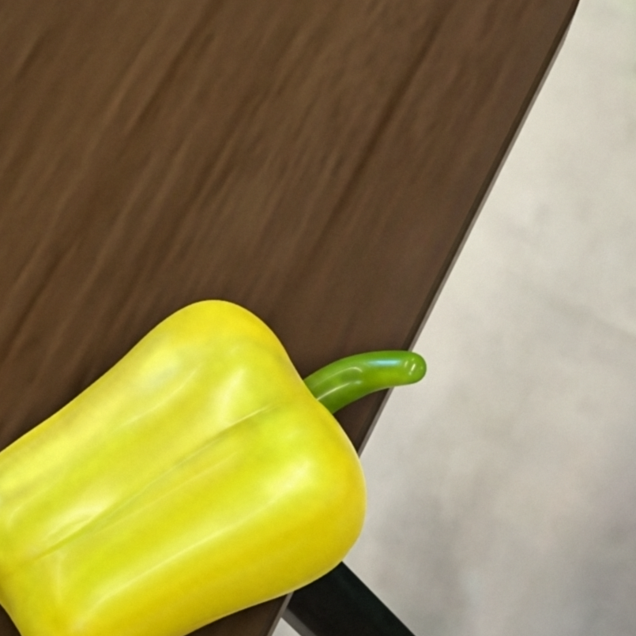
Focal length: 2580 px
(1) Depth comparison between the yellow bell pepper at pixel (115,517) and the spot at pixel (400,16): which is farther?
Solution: The spot at pixel (400,16)
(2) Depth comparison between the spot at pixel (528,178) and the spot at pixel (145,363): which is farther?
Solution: The spot at pixel (528,178)
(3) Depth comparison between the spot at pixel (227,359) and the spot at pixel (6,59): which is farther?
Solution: The spot at pixel (6,59)
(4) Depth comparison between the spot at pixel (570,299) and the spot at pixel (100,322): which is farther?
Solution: The spot at pixel (570,299)
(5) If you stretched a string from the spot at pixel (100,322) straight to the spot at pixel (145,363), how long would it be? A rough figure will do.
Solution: Approx. 5cm
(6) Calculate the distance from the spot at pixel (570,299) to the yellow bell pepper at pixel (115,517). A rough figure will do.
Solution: Approx. 83cm
